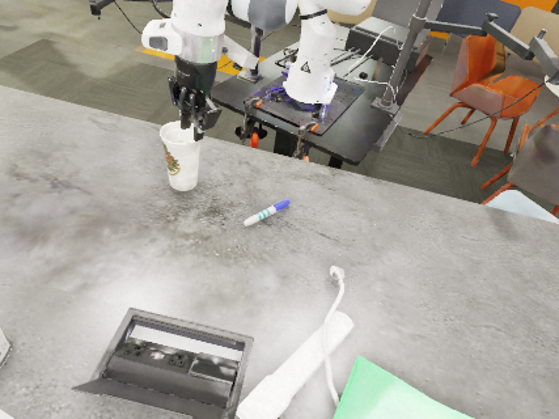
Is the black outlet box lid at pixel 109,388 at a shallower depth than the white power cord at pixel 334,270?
yes

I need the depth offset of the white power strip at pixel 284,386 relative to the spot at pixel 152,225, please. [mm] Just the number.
-227

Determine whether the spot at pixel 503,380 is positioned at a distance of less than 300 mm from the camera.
no

